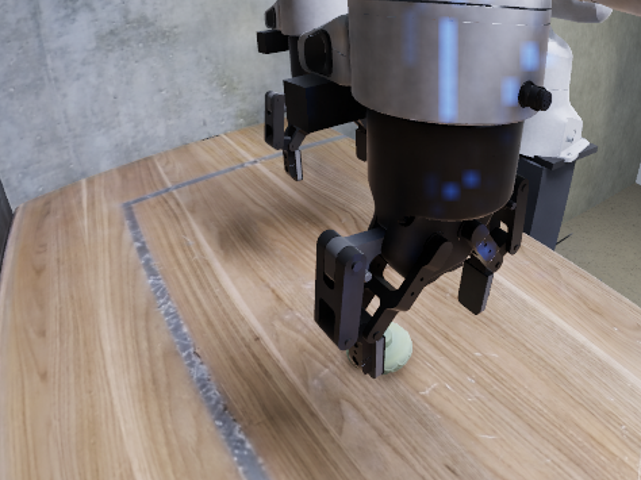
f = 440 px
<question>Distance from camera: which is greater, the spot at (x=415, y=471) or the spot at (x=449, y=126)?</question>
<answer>In this photo, of the spot at (x=415, y=471) and the spot at (x=449, y=126), the more distant one is the spot at (x=415, y=471).</answer>
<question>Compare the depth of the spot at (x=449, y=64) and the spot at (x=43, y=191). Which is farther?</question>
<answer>Between the spot at (x=449, y=64) and the spot at (x=43, y=191), the greater distance from the camera belongs to the spot at (x=43, y=191).</answer>
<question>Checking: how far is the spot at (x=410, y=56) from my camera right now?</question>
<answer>The camera sees the spot at (x=410, y=56) at a depth of 5.7 inches.</answer>
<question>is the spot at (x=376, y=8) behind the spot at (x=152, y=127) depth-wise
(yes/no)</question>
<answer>No.</answer>
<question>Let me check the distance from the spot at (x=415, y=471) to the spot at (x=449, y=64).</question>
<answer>Straight-line distance, the spot at (x=415, y=471) to the spot at (x=449, y=64): 11.9 inches.</answer>
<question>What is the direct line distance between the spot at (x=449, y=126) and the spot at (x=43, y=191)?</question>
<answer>The direct distance between the spot at (x=449, y=126) and the spot at (x=43, y=191) works out to 38.7 inches.</answer>
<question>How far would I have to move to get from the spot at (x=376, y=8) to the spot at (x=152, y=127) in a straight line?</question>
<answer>The spot at (x=152, y=127) lies at a distance from the spot at (x=376, y=8) of about 35.8 inches.</answer>
